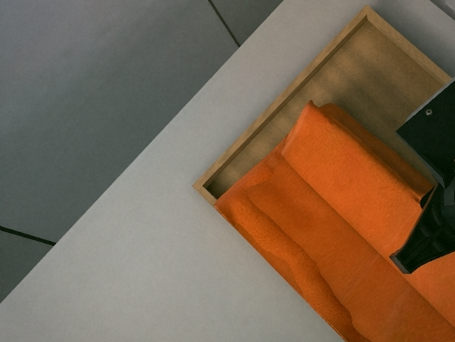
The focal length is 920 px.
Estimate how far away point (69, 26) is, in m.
0.980
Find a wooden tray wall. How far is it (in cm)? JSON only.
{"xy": [212, 171], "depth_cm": 98.6}
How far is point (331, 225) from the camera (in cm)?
94.7
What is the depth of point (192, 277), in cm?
99.4
